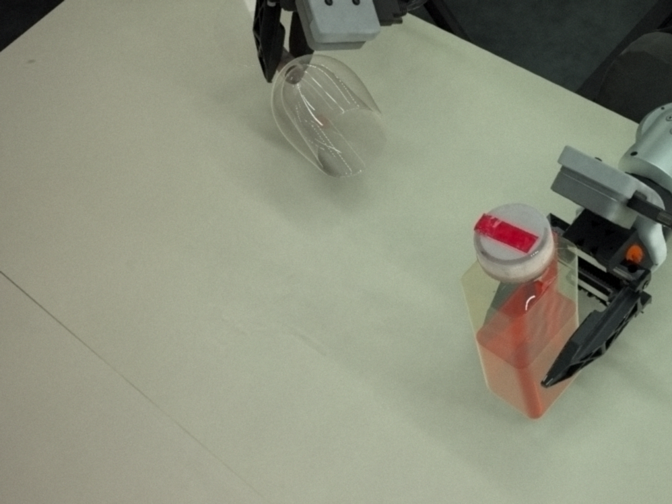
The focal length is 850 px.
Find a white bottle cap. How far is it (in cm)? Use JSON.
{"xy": [519, 224], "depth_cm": 42.3}
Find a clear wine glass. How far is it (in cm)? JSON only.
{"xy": [316, 110], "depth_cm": 57.3}
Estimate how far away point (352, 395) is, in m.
0.581
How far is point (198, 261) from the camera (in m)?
0.655
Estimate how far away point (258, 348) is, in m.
0.609
